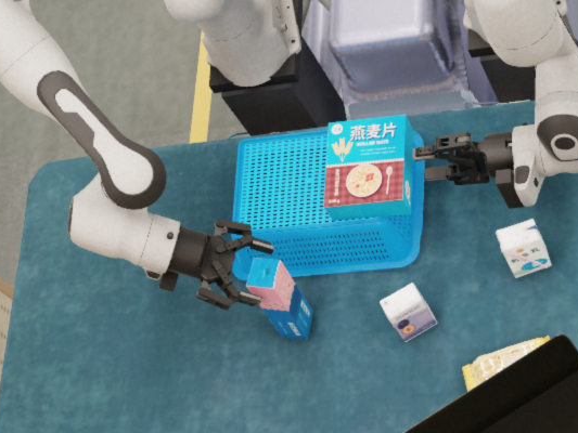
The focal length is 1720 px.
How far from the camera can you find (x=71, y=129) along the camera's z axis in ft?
8.800

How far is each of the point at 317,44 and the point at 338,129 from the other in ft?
2.425

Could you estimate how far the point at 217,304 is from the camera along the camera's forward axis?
2.792 m

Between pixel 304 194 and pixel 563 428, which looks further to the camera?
pixel 304 194

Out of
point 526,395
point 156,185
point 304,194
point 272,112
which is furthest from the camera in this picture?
point 272,112

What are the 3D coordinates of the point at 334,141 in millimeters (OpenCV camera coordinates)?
(78, -128, 2925)

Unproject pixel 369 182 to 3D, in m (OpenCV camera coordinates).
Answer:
(0.134, -0.057, 2.869)

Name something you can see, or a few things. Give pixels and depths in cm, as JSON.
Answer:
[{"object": "blue pink box", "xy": [291, 301], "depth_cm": 286.3}, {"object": "blue basket", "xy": [409, 249], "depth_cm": 296.0}, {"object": "large food box", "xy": [374, 180], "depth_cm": 286.8}]

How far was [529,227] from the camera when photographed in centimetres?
279.0

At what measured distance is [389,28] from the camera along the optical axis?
314.9 centimetres

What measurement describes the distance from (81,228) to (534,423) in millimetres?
1284

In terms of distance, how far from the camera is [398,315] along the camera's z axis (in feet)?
9.271

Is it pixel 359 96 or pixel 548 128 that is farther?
pixel 359 96

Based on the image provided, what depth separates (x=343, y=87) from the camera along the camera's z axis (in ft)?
10.916

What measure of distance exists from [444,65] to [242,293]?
69.9 cm

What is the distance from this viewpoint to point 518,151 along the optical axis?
2.791 m

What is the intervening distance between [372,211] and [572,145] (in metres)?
0.366

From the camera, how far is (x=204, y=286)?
278.5 centimetres
